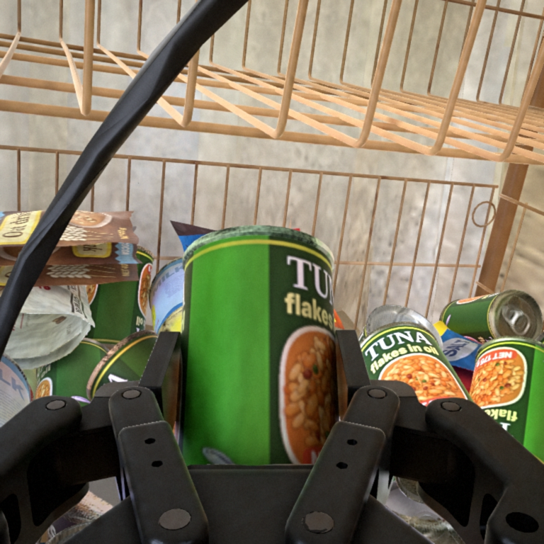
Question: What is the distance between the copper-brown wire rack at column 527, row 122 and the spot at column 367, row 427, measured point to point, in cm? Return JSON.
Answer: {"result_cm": 35.3}

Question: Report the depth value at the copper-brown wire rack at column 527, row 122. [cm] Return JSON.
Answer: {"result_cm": 43.3}

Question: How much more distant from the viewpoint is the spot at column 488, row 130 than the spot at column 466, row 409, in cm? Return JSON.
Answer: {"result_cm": 17.2}

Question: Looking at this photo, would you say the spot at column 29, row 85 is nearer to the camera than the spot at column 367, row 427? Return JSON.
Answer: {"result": false}

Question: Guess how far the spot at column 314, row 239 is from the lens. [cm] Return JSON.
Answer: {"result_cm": 21.0}

